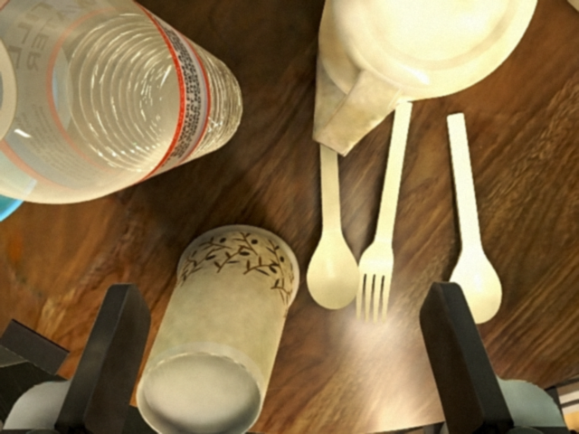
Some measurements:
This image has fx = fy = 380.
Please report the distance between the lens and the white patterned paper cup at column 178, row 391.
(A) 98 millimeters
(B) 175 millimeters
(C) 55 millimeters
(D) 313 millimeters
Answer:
B
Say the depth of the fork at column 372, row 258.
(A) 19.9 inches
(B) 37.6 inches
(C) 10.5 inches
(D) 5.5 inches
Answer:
C
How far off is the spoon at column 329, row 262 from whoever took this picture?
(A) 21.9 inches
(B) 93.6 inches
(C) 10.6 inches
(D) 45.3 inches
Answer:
C
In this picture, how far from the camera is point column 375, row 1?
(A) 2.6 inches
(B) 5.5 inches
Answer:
B
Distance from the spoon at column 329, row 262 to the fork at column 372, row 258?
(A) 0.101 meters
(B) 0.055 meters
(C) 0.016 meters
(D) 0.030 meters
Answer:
D
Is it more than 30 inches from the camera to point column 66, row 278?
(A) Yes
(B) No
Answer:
B
